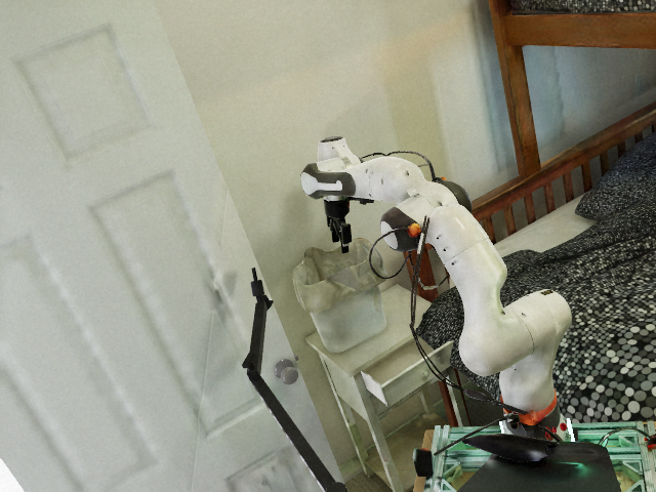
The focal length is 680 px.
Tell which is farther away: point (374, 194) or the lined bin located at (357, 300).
lined bin located at (357, 300)
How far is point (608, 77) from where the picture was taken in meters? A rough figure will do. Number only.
2.7
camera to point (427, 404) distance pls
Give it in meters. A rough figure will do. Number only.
2.7
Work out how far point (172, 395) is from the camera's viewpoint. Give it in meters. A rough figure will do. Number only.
1.9
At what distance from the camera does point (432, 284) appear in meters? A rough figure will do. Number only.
2.4
